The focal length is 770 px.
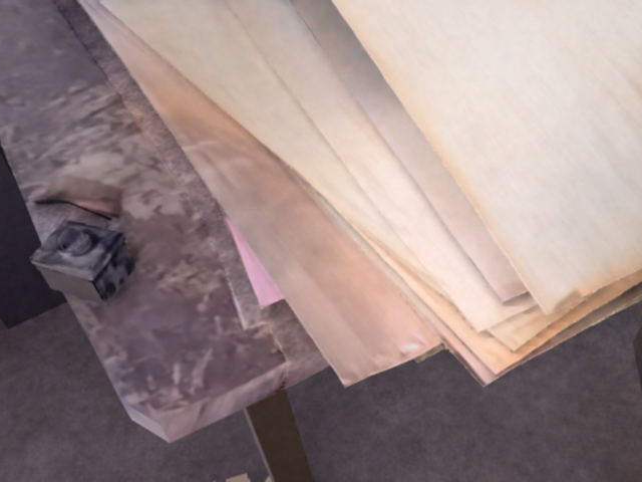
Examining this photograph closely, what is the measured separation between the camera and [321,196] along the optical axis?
87.8 cm

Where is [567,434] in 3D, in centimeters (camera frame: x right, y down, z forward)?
(49.6, 38.9, 156.3)

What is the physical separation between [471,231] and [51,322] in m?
1.513

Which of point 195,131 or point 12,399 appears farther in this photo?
point 12,399

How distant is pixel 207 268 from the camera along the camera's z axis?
0.912 meters

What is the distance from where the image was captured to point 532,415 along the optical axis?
1604mm

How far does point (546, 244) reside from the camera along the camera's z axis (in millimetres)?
638

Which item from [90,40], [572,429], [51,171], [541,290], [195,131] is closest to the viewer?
[541,290]

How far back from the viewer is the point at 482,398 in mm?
1650

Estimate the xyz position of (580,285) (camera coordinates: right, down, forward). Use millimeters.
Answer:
(204, 35, 611)

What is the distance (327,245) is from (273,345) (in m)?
0.122

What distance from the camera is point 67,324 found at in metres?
1.987

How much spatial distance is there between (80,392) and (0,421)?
19.6 cm

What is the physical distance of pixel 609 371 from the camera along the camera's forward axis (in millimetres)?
1649

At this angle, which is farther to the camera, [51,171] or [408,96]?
[51,171]

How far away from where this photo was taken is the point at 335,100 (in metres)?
0.970

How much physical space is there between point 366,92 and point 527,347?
0.414 meters
